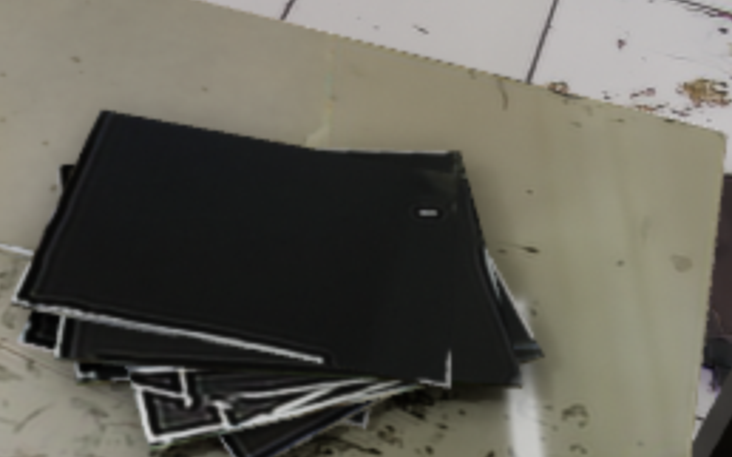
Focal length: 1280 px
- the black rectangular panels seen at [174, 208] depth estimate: 38 cm
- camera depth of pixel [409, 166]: 40 cm
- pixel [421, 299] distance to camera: 37 cm
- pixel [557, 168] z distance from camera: 43 cm
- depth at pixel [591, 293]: 39 cm
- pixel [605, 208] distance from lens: 42 cm
